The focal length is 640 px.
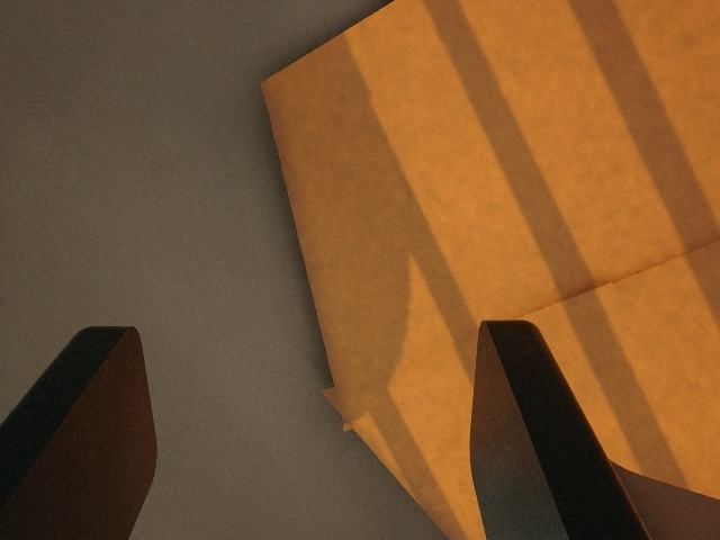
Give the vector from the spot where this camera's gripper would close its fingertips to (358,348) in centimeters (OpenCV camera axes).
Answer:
(0.6, 0.4, 7.4)

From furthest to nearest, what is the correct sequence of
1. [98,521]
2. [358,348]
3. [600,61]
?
[358,348] → [600,61] → [98,521]

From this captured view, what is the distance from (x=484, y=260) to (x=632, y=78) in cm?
4.7

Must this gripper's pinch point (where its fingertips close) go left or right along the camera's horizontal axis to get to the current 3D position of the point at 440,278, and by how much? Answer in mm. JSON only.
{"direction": "right", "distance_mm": 24}

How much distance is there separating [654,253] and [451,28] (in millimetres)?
62

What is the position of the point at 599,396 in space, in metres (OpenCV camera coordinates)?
(0.052, 0.027, 0.139)

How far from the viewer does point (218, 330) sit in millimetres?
179

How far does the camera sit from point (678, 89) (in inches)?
4.88

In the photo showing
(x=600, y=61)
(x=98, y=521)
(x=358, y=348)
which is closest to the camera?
(x=98, y=521)

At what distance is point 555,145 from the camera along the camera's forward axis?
5.21 inches

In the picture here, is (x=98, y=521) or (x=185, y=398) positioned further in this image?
(x=185, y=398)

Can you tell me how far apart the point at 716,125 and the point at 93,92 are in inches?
5.73

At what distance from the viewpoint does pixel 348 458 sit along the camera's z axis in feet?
0.594

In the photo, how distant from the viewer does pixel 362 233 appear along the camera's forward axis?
5.83 inches

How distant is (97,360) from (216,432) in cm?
13.1

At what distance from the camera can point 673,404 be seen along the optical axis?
0.445 ft

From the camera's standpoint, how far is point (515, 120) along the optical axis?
133 mm

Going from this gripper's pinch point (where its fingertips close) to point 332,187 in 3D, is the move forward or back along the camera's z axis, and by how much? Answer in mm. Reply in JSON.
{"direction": "forward", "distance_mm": 67}

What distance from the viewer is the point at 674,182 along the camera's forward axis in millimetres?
128

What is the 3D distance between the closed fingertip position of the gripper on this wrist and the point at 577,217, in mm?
79

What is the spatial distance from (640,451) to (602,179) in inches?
2.36

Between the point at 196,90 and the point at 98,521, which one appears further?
the point at 196,90

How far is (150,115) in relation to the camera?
0.165 m

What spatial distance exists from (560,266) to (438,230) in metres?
0.027

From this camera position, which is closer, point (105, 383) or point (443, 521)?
point (105, 383)

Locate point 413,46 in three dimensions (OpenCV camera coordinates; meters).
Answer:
(0.011, -0.047, 0.136)

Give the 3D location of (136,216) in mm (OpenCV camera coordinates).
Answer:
(-61, -15, 175)
